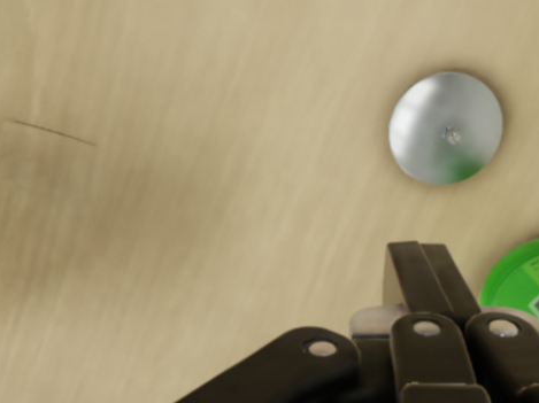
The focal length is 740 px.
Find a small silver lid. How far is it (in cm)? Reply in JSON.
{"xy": [446, 146], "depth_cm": 31.9}
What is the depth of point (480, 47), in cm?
32.1
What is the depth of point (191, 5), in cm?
30.8
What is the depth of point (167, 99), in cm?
32.0
